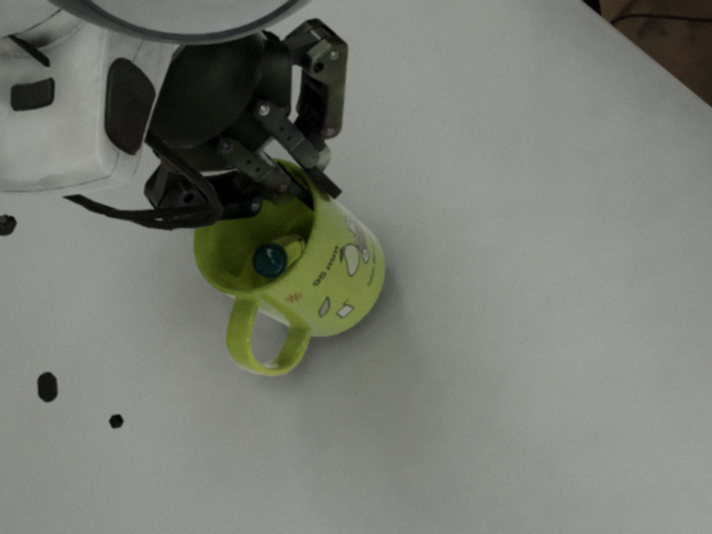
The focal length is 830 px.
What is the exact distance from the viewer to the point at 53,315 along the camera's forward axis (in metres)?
0.667

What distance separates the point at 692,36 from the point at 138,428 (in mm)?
1143

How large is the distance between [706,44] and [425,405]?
106.5cm

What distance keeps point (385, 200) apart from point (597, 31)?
188mm

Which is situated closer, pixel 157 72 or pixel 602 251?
pixel 157 72

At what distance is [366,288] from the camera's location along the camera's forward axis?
523 millimetres

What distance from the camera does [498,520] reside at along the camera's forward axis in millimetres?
478

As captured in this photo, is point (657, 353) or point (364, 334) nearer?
point (657, 353)

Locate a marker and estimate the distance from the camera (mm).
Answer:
(273,254), 449 mm

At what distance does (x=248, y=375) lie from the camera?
1.894ft

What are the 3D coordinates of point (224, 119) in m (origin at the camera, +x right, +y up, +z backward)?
(-0.058, 0.065, -0.366)

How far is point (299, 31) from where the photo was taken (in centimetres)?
41.8

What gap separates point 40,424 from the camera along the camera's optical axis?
63.0 cm

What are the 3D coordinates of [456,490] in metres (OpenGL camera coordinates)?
(0.060, -0.133, -0.493)

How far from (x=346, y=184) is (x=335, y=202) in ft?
0.366

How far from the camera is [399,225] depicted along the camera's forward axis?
22.72 inches

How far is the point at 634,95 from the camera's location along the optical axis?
54.7 cm

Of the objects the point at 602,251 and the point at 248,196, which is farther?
the point at 602,251
